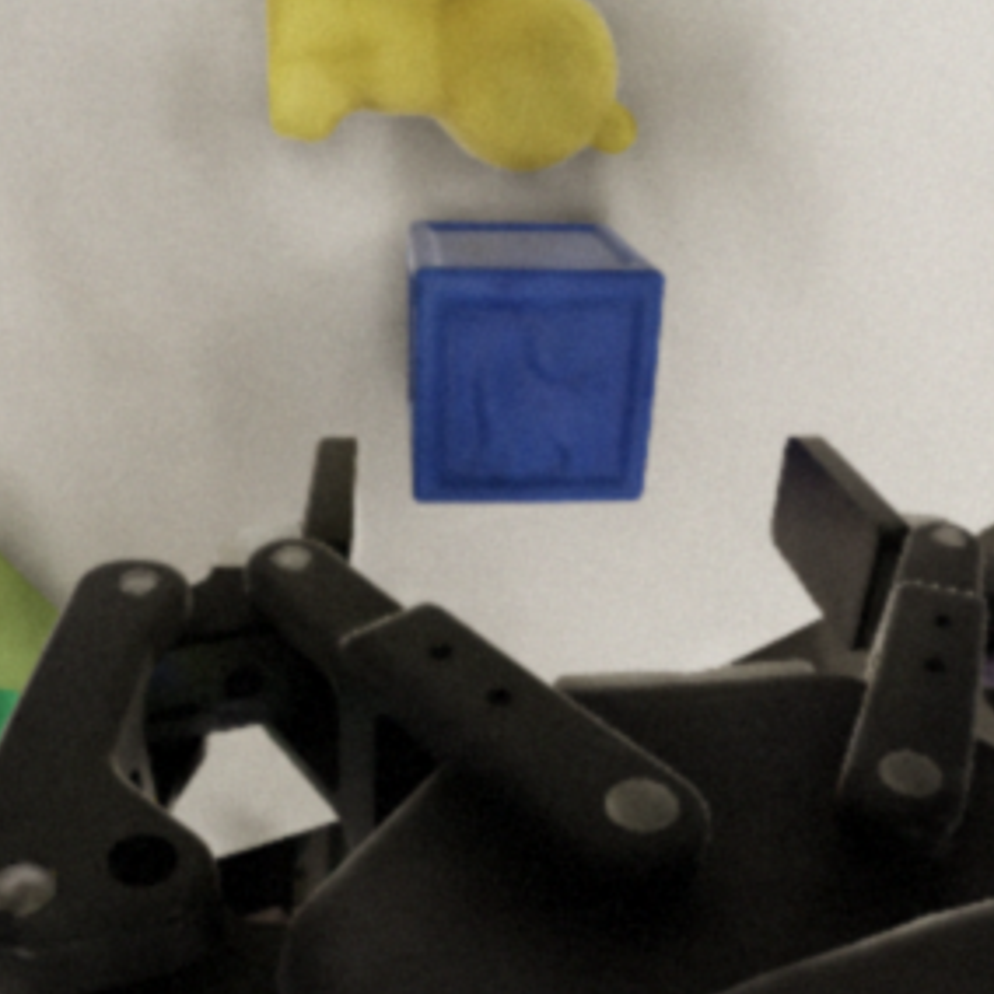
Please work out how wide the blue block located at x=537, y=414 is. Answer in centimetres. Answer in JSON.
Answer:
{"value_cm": 5.4}
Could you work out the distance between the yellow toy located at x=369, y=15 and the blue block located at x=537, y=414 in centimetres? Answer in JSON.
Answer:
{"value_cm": 9.5}
